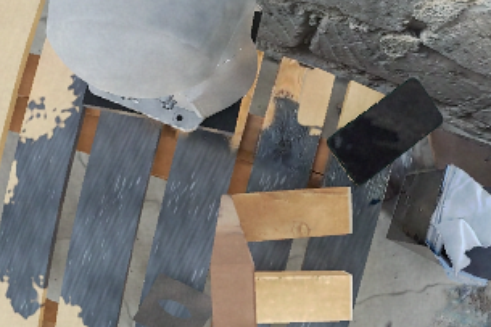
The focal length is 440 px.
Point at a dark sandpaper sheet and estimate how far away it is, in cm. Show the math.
Pixel: (168, 290)
Opposite edges: (146, 296), (204, 324)
Apparent span = sqrt((204 - 146)**2 + (324 - 296)**2) = 64 px
True span ~ 8.9 cm
Depth = focal length * true span / apparent span = 440 * 8.9 / 64 = 61.2 cm
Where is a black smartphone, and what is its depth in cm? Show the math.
Pixel: (364, 160)
Opposite edges: (368, 107), (402, 154)
Apparent span = sqrt((402 - 368)**2 + (154 - 107)**2) = 58 px
True span ~ 8.1 cm
Depth = focal length * true span / apparent span = 440 * 8.1 / 58 = 61.4 cm
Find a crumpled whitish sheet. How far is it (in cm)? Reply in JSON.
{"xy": [459, 203], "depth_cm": 80.0}
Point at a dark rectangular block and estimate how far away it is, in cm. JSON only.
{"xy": [420, 186], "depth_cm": 91.1}
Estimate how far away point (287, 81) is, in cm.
58.2
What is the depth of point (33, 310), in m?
0.59
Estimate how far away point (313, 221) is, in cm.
55.1
